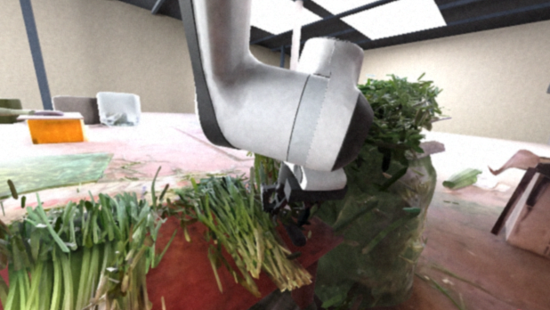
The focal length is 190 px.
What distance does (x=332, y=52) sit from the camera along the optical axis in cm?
20.5

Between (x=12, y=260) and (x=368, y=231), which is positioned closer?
(x=12, y=260)

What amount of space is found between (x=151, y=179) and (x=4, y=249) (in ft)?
3.482

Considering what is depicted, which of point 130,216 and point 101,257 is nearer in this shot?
point 101,257

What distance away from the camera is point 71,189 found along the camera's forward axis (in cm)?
105.1

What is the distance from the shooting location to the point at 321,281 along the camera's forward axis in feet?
1.851

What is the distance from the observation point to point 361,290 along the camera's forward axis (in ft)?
1.677

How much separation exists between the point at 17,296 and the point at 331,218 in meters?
0.487

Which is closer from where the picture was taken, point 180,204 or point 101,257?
point 101,257

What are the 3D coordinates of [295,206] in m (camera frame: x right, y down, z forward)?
(0.044, 0.107, 0.401)

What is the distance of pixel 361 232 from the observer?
1.599 feet

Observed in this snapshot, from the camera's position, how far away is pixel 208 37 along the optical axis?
0.436 feet

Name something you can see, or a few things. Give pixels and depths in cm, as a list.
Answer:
- plastic crate [535, 219]: 75.5 cm

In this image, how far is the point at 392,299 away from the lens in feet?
1.695

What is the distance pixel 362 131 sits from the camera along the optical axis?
0.169 meters

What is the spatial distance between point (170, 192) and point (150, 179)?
10.59 inches

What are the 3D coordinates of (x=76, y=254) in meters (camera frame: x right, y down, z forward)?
(-0.271, 0.135, 0.267)

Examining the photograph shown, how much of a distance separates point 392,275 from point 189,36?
65.0 cm
